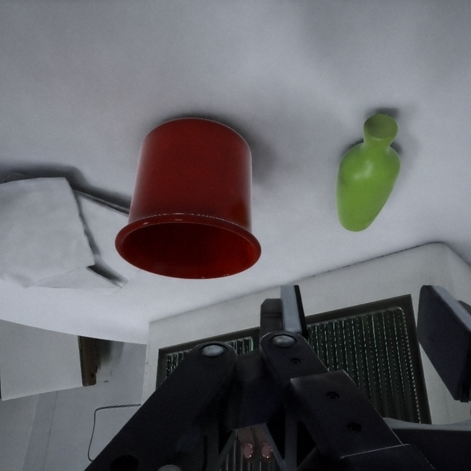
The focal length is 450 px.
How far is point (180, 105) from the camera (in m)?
0.287
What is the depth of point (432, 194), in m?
0.379
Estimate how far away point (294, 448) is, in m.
0.095
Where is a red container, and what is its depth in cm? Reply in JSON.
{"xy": [200, 181], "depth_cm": 26.9}
